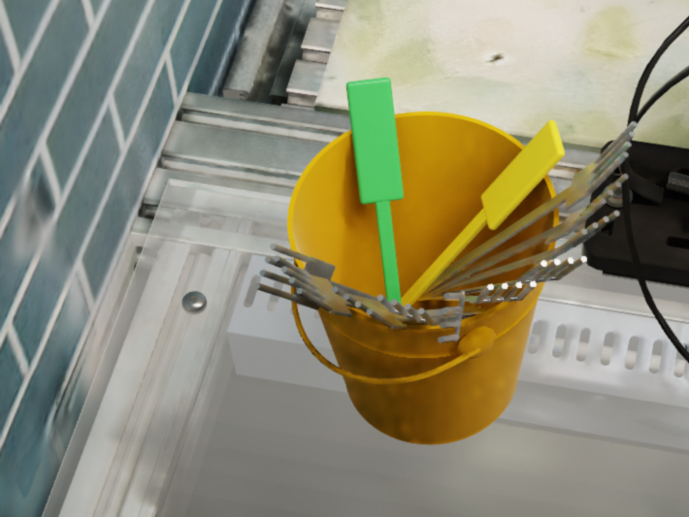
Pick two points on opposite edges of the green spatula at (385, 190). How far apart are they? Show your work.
Actual span ≈ 1.8 cm
Endpoints: (359, 194), (402, 189)
Span in the image = √((402 - 359)² + (194 - 189)²) = 43 px
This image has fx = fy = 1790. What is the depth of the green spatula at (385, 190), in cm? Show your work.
Depth = focal length × actual span / span in the image = 1790 × 1.8 / 43 = 74.9 cm
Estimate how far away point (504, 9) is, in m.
0.928
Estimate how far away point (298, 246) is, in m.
0.703
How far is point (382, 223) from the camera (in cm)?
73.7
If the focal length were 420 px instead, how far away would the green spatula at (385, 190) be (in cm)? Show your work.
Depth = focal length × actual span / span in the image = 420 × 1.8 / 43 = 17.6 cm
